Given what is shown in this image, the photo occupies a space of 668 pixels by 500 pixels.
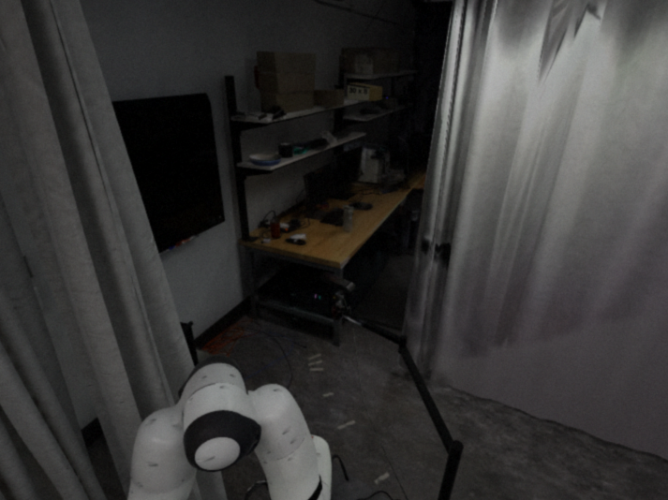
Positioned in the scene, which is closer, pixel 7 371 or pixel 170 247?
pixel 7 371

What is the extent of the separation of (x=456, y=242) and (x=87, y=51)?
1.968 meters

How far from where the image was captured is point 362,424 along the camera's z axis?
8.009 ft

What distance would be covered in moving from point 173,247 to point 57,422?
1.769 metres

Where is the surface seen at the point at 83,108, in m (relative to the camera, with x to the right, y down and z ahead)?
(-0.377, -0.215, 0.576)

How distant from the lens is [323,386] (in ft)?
8.933

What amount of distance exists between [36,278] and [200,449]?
171.4cm

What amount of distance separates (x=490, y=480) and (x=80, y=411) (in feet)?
7.694

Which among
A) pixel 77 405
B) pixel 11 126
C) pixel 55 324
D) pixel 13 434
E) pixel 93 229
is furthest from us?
pixel 77 405

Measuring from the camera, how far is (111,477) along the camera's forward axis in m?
2.102

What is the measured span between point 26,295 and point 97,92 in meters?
0.407

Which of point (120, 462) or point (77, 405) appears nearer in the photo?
point (120, 462)

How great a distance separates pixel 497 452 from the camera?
7.489 feet

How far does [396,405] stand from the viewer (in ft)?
8.465

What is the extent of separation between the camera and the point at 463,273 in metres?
2.318

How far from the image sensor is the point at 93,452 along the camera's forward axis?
2.233 meters

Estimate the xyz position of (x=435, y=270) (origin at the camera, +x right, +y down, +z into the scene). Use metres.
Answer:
(0.648, 0.128, 2.410)

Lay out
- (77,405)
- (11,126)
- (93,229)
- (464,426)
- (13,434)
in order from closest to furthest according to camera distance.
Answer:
(11,126), (93,229), (13,434), (77,405), (464,426)

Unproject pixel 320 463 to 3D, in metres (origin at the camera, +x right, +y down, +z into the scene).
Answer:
(-0.028, 0.477, 0.847)

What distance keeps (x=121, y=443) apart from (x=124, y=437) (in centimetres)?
9.4

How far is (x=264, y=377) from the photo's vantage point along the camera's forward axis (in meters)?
2.783

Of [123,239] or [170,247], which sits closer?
[123,239]

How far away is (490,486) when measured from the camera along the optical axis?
209.9 centimetres
